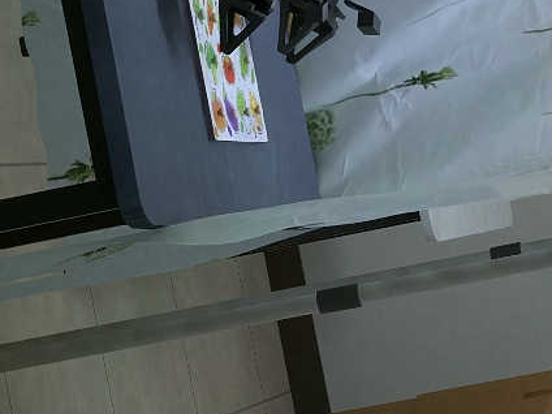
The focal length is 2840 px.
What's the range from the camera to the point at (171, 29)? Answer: 3.79 m
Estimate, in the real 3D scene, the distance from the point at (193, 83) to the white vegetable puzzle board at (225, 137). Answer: 0.12 m
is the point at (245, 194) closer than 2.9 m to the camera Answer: nope
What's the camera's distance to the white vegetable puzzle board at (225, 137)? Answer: 3.93 m
